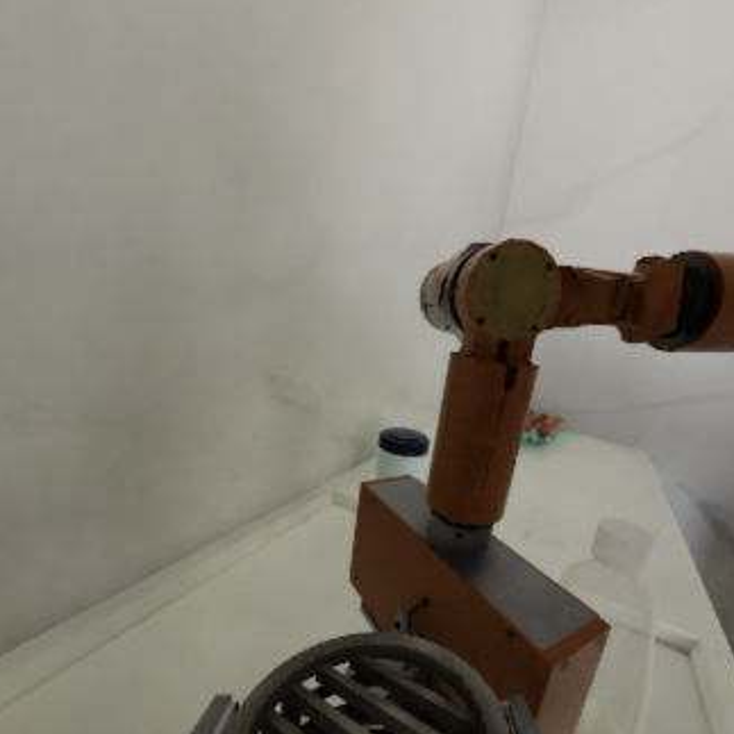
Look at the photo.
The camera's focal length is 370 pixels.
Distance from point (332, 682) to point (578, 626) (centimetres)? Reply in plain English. Measured point to point, point (578, 626) and point (332, 682) are 10.7 centimeters apart.
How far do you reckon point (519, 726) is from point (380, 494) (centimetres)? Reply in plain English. Going straight from point (519, 726) to point (380, 494) covers 16.1 centimeters.
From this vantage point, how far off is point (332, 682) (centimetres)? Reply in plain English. The distance from the camera to point (332, 682) is 10.0 centimeters.
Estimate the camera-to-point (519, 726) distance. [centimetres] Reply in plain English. The distance between the lens and point (519, 726) is 7.6 centimeters.
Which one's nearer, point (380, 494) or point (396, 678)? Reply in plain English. Of point (380, 494) and point (396, 678), the one in front from the camera's view is point (396, 678).
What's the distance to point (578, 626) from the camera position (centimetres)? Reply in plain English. Point (578, 626) appears at a camera distance of 13.4 centimeters.
